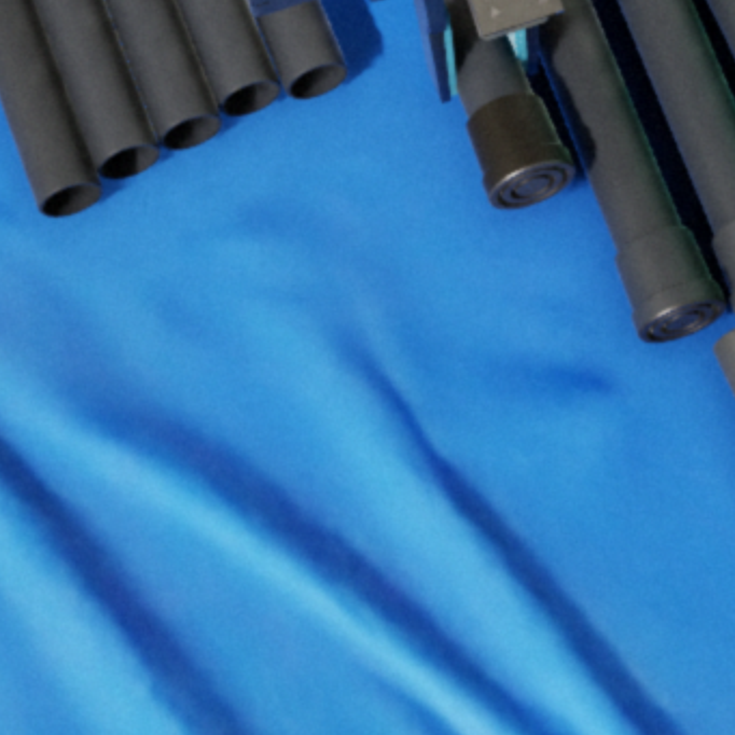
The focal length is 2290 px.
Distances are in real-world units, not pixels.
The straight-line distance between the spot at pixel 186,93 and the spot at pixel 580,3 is 14.8 centimetres.
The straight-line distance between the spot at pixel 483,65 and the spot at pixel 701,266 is 10.5 centimetres.
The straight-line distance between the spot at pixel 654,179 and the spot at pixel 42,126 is 22.2 centimetres.
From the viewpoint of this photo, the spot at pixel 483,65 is 81.3 centimetres away.
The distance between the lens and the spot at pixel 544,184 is 81.0 centimetres.
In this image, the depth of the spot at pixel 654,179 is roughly 81.1 centimetres.
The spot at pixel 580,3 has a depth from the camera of 83.6 centimetres.
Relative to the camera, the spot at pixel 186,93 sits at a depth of 83.1 centimetres.
